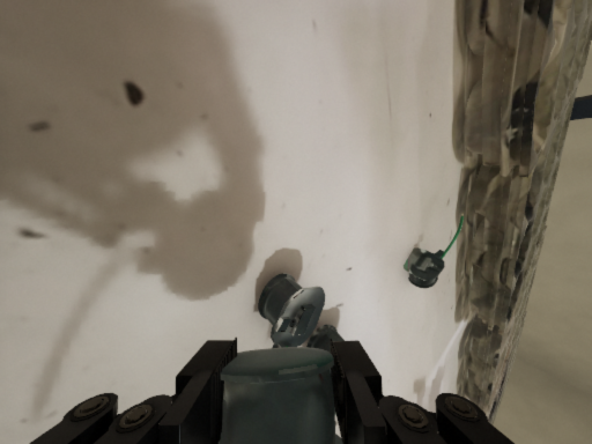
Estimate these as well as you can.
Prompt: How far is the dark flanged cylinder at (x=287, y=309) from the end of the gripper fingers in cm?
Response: 3.8 cm, roughly.

